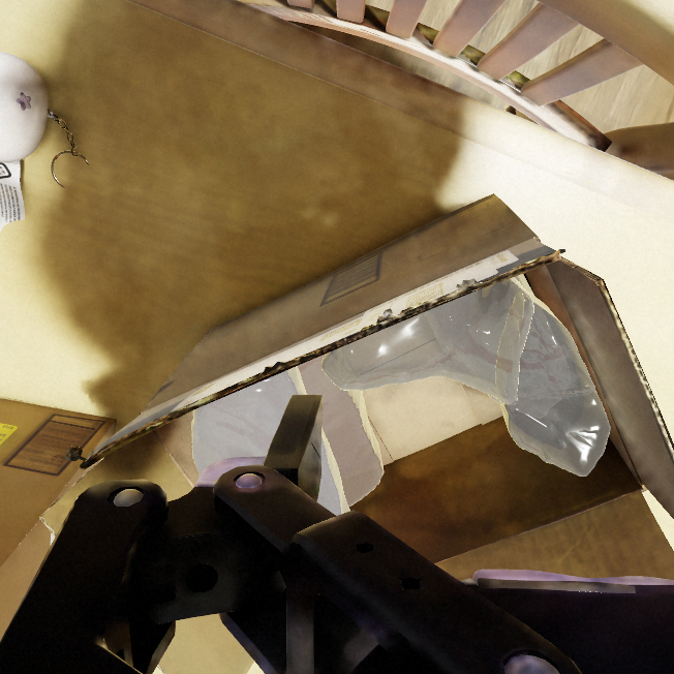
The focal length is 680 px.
For the point at (470, 581) versus the point at (461, 232), the deeper object is the point at (461, 232).
The distance between the lens and the white plush toy @ (9, 89) is 0.410 m.
Of the two, the point at (336, 236) and the point at (535, 261), the one nearest the camera is the point at (535, 261).
The estimated depth of the point at (633, 98) from the camera is 1.143 m.
The depth of the point at (655, 361) is 0.493 m.
The range from the camera to the point at (256, 80) is 0.444 m.
